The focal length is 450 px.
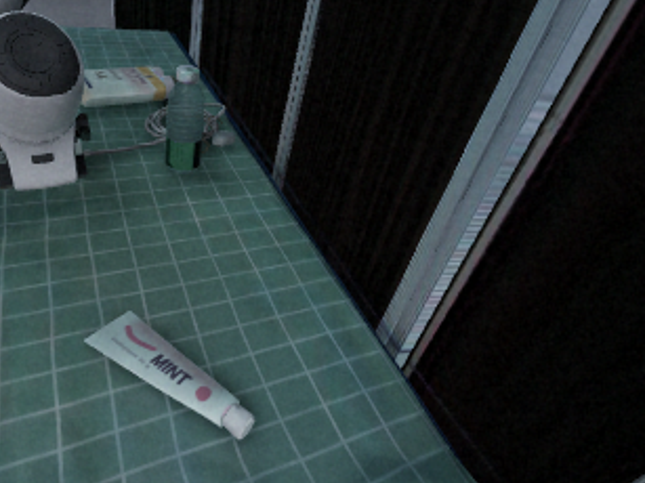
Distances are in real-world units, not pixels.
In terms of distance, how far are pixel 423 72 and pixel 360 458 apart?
0.499m

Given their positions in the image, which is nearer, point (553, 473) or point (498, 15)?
point (498, 15)

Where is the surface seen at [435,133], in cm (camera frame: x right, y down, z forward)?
(15.7, -15.6, 64.0)

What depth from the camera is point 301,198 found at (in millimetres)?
1063

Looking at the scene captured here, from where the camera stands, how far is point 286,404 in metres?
0.469

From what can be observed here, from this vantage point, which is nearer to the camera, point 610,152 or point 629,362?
point 610,152

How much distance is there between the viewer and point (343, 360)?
0.524 metres

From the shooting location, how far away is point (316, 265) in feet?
2.056

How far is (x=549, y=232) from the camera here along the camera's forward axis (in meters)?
0.598

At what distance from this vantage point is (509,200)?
0.583m

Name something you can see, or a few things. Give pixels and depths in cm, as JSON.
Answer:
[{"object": "clear plastic bottle", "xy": [188, 103], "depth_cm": 63.4}, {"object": "white toothpaste tube", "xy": [198, 387], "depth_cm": 43.2}]

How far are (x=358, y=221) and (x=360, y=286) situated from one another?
123 mm

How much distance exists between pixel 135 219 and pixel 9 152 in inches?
7.47

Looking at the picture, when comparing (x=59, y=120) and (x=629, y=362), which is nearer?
(x=59, y=120)

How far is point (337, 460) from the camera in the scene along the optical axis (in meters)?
0.441

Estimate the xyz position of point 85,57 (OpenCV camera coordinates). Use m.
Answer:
(-0.543, -0.420, 0.953)

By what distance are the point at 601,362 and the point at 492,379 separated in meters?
0.155

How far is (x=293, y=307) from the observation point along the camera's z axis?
562mm
